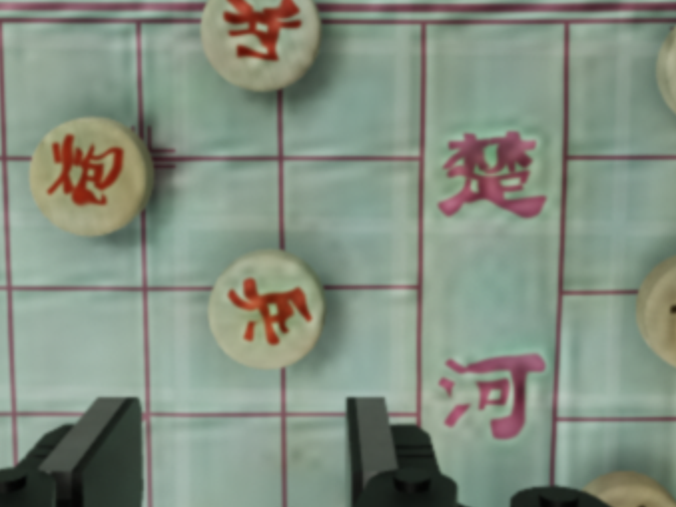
For my lab report, what is the width of the xiangqi cannon located at (x=90, y=194)? -> About 2.5 cm
Tell me how wide the xiangqi soldier located at (x=266, y=290) is. -> About 2.5 cm
Checking: how far is the xiangqi soldier located at (x=266, y=290) from the xiangqi disc located at (x=250, y=28)? -> About 5.5 cm
